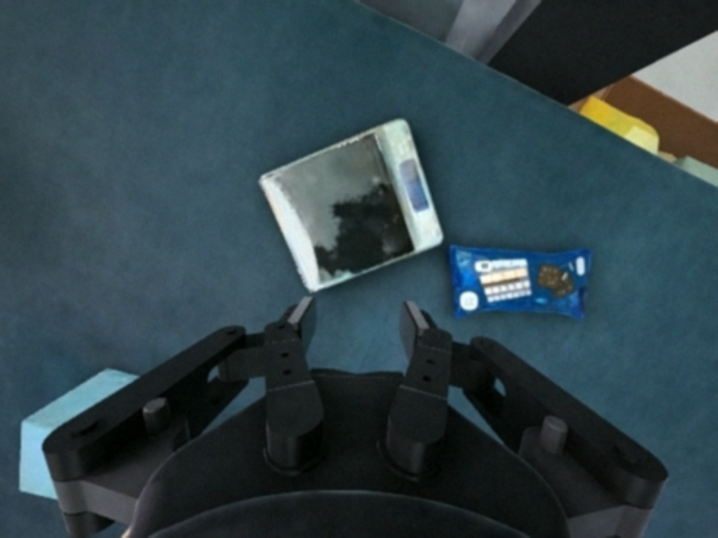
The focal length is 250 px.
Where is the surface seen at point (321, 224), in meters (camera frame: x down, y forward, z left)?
(-0.036, 0.205, 0.030)

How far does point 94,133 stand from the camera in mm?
207

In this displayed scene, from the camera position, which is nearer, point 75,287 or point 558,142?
point 558,142

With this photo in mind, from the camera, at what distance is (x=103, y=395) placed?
0.740ft

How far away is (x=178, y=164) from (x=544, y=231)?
320mm

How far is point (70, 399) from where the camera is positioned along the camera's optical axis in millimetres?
214

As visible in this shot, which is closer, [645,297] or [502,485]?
[502,485]

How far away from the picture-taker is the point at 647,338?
0.245 metres

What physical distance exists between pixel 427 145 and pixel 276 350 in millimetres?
198

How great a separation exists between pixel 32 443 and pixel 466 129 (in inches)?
16.43

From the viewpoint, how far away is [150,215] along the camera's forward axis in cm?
22.1

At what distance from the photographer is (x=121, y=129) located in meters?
0.206

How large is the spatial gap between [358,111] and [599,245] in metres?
0.241

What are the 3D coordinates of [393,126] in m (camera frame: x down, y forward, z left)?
(-0.108, 0.193, -0.026)

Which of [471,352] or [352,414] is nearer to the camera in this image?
[352,414]

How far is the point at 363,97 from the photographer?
201mm

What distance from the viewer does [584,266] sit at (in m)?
0.214
